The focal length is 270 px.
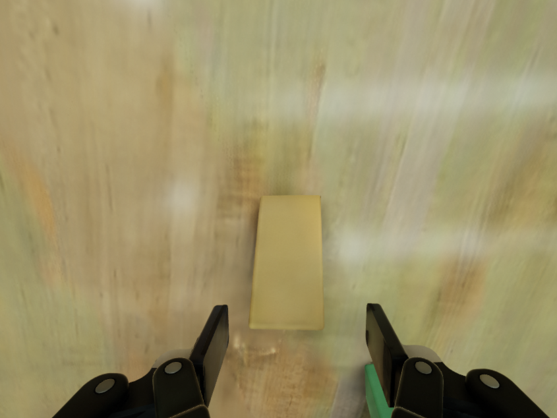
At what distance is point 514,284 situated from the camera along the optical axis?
0.586 feet

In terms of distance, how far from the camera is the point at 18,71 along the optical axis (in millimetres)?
143

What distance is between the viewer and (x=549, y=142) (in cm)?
14.3

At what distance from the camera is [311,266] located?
0.469ft

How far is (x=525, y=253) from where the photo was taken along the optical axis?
0.557 feet

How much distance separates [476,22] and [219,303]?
224mm

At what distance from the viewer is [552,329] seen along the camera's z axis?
0.629 feet

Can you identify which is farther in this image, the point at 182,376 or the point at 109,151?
the point at 109,151

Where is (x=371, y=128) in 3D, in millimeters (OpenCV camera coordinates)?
(53, -46, 145)

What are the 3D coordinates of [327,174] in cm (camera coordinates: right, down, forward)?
(2.9, -2.1, 15.6)

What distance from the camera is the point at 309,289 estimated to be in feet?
0.45

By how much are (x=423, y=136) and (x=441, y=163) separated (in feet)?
0.07

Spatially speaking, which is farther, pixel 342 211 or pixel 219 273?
pixel 219 273

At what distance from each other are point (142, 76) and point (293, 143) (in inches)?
3.43

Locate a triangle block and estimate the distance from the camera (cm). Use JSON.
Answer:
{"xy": [283, 273], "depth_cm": 14.2}

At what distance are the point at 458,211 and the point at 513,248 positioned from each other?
0.05m

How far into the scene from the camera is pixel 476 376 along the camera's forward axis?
0.08 metres

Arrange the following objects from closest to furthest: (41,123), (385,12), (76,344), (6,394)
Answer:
(385,12)
(41,123)
(76,344)
(6,394)
